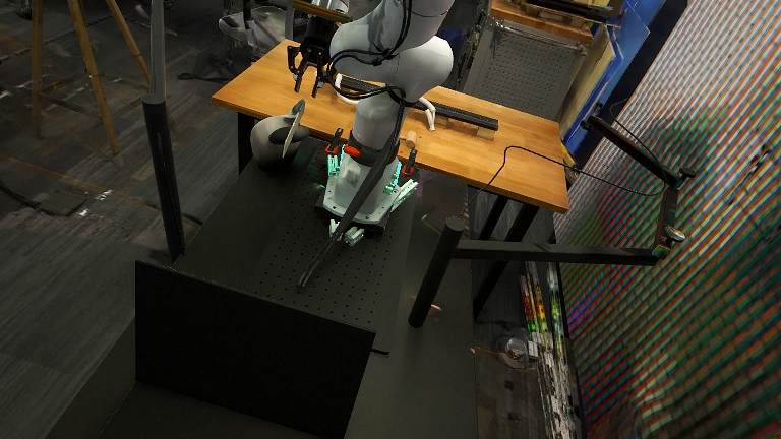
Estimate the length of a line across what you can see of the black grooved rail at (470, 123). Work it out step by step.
Actual size ≈ 22.7 cm
Endpoints: (435, 113), (497, 131)
Size in the image = √((497 − 435)² + (131 − 113)²) = 65 px
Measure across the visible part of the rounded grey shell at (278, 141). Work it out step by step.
Actual size ≈ 15.6 cm
Endpoints: (253, 155), (306, 127)
Size in the image = √((306 − 253)² + (155 − 127)²) = 60 px
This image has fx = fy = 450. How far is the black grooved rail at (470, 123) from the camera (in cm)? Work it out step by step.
Distance from the camera = focal length × actual size / size in the image = 450 × 22.7 / 65 = 157.2 cm
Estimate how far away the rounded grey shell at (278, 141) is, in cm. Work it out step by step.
Distance from the camera = focal length × actual size / size in the image = 450 × 15.6 / 60 = 117.0 cm
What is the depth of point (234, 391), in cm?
68.4
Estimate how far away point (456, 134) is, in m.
1.611
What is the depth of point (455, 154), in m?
1.508
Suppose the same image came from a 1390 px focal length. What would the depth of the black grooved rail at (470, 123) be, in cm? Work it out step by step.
Distance from the camera = focal length × actual size / size in the image = 1390 × 22.7 / 65 = 485.4 cm
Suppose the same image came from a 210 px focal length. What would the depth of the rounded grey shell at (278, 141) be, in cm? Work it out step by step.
Distance from the camera = focal length × actual size / size in the image = 210 × 15.6 / 60 = 54.6 cm
